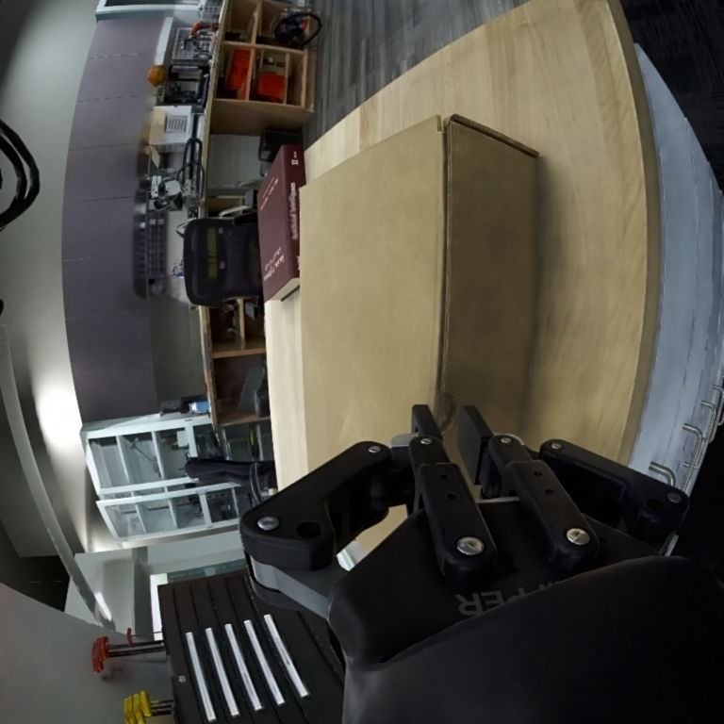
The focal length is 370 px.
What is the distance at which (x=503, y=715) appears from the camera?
22mm

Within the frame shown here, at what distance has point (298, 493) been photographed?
0.09 m

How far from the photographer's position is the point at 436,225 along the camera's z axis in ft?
0.57

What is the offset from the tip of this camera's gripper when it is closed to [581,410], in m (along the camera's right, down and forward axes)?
(0.096, 0.000, 0.027)

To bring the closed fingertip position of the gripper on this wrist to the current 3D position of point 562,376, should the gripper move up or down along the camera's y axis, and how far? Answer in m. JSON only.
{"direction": "up", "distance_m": 0.020}

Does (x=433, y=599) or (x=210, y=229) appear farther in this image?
(x=210, y=229)

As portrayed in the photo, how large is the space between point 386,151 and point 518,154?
0.269ft

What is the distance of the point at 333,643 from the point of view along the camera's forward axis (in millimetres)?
63

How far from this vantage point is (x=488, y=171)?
17.4 centimetres

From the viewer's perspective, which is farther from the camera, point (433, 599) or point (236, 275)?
point (236, 275)

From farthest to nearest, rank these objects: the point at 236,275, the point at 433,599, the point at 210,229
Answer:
the point at 236,275 → the point at 210,229 → the point at 433,599

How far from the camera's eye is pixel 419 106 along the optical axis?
0.28m

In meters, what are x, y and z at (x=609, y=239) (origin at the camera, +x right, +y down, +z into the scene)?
(0.139, -0.068, 0.164)

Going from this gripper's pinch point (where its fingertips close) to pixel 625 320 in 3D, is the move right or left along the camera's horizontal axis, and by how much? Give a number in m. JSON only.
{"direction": "right", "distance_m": 0.106}

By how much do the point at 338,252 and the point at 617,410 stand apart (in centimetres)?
22.4

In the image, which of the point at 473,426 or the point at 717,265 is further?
the point at 717,265

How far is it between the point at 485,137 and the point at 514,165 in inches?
1.13

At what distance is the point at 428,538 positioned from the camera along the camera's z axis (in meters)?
0.08

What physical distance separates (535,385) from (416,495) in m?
0.16

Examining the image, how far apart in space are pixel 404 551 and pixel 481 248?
159 mm

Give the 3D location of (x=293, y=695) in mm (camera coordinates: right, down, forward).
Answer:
(-145, 709, 537)

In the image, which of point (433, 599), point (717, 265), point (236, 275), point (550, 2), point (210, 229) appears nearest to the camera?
point (433, 599)

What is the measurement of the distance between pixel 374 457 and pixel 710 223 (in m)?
0.48

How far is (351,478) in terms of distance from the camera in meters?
0.10

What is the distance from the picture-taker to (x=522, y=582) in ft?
0.20

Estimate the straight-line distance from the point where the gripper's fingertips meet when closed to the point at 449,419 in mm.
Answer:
39

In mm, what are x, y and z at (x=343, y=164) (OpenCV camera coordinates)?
(-14, -150, 249)
